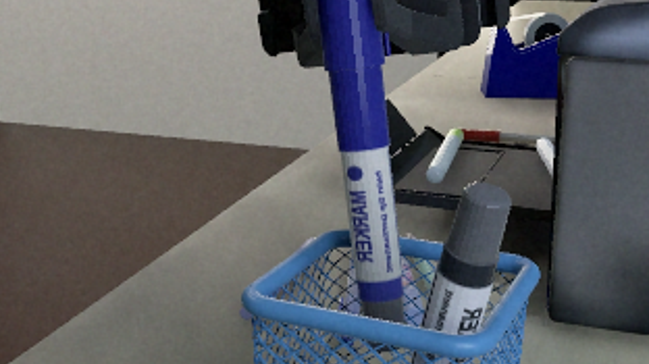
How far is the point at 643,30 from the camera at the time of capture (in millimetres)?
471

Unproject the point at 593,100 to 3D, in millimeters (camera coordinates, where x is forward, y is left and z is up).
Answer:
(486, -130, 39)

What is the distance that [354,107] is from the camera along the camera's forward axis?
31.8 centimetres

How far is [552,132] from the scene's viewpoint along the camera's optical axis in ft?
3.244

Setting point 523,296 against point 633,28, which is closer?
point 523,296

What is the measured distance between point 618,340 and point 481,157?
10.47 inches

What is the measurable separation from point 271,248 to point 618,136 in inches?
9.44

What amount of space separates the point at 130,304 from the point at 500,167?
0.313 m

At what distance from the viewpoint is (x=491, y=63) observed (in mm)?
1146

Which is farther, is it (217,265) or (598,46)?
(217,265)

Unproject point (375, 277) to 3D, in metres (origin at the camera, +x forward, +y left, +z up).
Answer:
(0.328, -0.017, -0.032)

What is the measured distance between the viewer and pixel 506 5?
393 millimetres

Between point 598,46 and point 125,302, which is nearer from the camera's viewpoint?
point 598,46

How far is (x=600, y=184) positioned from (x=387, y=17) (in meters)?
0.220

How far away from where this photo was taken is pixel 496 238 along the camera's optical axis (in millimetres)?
263

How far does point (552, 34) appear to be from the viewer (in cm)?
115.2

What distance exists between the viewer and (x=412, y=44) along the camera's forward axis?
356mm

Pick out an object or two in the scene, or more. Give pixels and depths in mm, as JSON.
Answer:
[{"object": "black marker", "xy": [475, 221], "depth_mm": 260}, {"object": "blue mesh pen holder", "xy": [302, 315], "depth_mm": 287}, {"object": "blue marker", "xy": [379, 234], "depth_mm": 326}, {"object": "white highlighter", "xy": [450, 150], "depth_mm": 733}, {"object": "tape", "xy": [535, 26], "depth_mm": 1146}]
